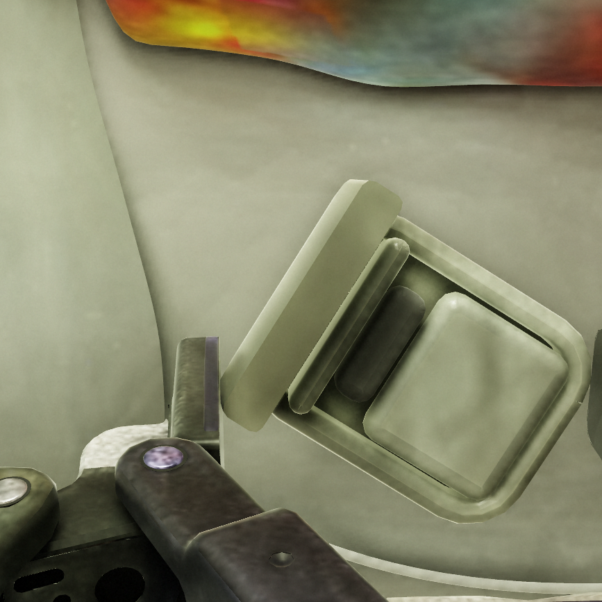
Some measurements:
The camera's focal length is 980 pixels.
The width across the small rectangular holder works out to 5 centimetres.
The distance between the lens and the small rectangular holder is 16 centimetres.
